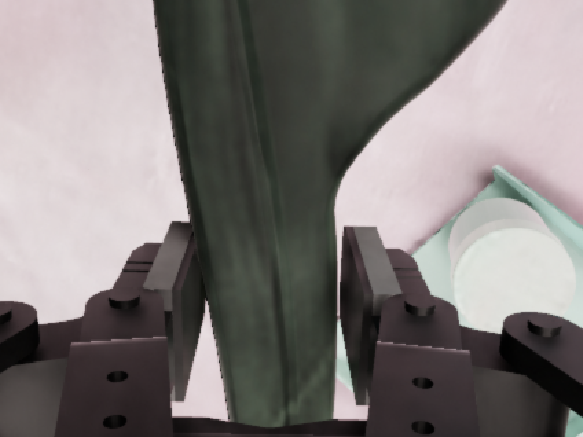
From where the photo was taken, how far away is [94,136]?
1.199 ft

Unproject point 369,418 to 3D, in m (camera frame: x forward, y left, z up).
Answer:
(0.080, -0.008, -0.022)

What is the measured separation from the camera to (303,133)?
12.7cm

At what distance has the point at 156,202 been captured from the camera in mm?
371

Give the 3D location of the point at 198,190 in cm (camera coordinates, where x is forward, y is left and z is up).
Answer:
(13.3, 1.7, 0.5)

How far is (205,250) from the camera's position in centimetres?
14.0

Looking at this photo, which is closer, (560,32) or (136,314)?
(136,314)

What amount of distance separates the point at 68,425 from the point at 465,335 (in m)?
0.067

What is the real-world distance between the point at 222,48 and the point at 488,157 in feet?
0.800

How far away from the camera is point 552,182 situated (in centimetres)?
33.7

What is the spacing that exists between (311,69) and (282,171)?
0.019 meters

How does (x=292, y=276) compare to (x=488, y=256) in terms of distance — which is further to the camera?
(x=488, y=256)

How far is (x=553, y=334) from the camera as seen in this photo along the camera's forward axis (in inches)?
4.28

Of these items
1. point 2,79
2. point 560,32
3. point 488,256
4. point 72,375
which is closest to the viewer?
point 72,375

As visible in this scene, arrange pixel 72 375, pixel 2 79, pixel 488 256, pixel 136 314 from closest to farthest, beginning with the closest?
pixel 72 375, pixel 136 314, pixel 488 256, pixel 2 79

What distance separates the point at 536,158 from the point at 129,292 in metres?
0.262

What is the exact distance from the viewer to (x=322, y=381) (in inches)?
6.19

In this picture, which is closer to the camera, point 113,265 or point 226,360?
point 226,360

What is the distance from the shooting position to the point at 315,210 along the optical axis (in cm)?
13.6

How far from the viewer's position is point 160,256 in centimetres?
13.6

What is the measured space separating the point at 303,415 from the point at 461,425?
3.39 inches

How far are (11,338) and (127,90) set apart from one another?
0.875 feet

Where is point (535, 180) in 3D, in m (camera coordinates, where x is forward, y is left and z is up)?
(0.339, -0.113, 0.017)
